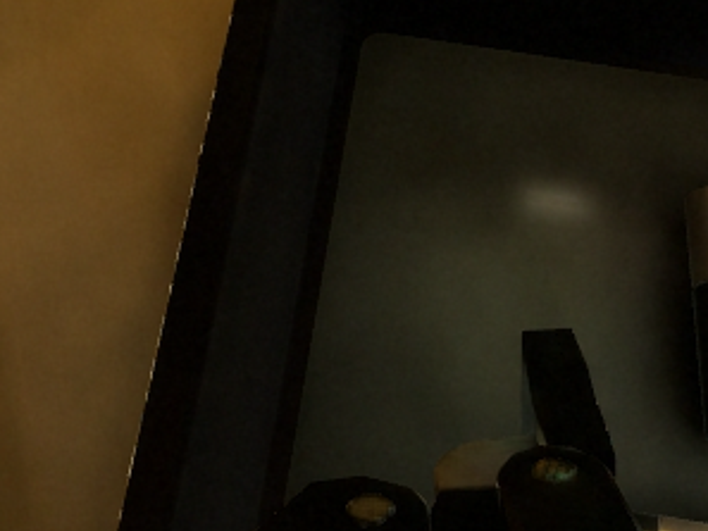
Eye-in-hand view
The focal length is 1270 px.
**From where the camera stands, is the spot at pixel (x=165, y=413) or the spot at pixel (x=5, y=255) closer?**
the spot at pixel (x=165, y=413)

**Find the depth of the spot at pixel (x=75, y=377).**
Depth: 24.6 centimetres.

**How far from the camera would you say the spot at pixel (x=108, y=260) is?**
25.4 centimetres from the camera.

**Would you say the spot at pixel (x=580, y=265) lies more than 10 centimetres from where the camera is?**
Yes

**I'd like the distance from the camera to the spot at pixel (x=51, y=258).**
About 25.4 centimetres.

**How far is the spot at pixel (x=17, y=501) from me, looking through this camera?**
Approximately 23.8 centimetres.

